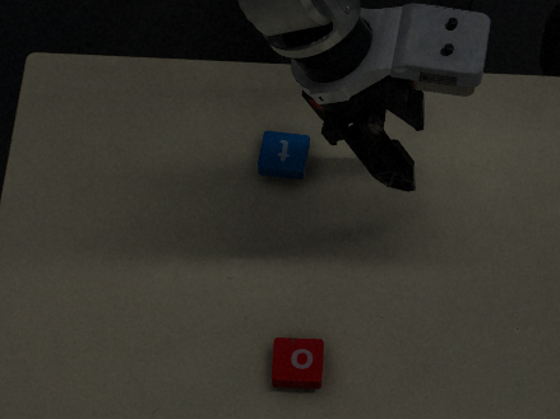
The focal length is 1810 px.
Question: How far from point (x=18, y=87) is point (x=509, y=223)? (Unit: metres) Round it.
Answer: Approx. 1.2 m

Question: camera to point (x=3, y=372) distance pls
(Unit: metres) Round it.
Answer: Approx. 1.2 m

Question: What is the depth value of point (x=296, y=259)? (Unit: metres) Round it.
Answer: Approx. 1.2 m

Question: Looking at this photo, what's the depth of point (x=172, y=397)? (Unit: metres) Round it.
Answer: Approx. 1.1 m

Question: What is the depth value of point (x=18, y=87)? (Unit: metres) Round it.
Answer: Approx. 2.3 m

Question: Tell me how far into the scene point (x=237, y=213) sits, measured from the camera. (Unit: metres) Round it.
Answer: Approx. 1.2 m

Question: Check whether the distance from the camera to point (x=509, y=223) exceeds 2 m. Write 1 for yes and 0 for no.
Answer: 0

